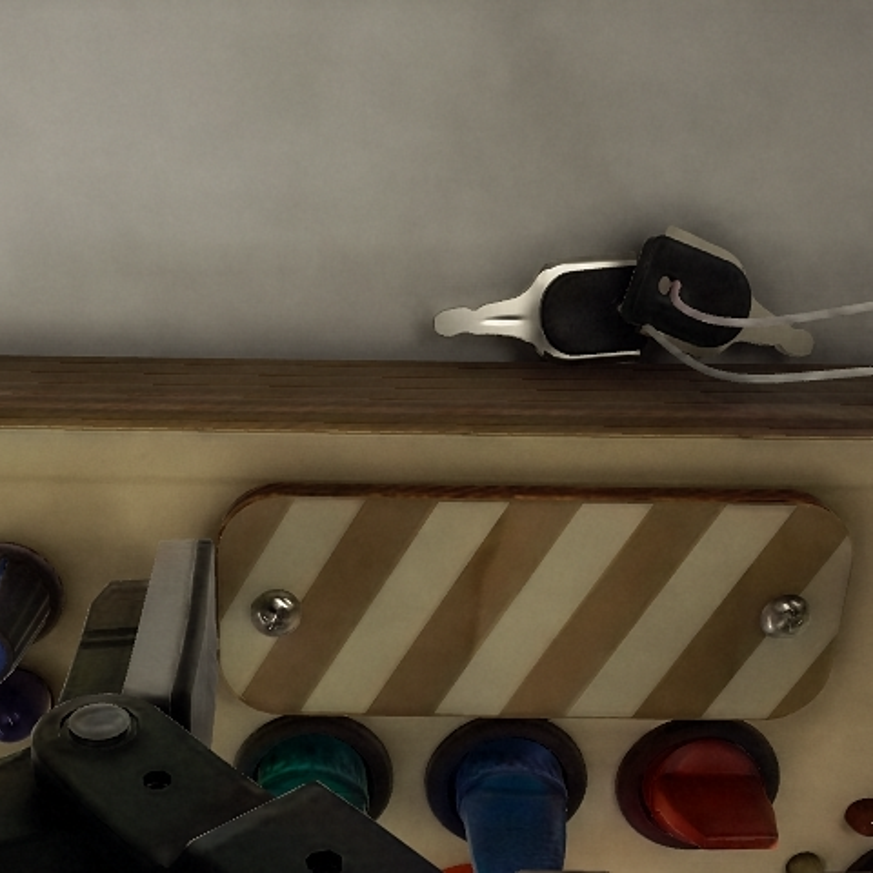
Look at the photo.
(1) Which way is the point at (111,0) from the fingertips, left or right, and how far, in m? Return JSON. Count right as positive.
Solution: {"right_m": -0.058}
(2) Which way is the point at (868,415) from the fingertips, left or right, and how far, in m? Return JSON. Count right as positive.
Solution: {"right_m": 0.045}
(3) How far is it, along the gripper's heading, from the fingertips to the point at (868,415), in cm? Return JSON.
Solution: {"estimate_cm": 0.6}
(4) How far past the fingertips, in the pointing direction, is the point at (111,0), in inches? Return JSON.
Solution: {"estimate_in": 1.1}
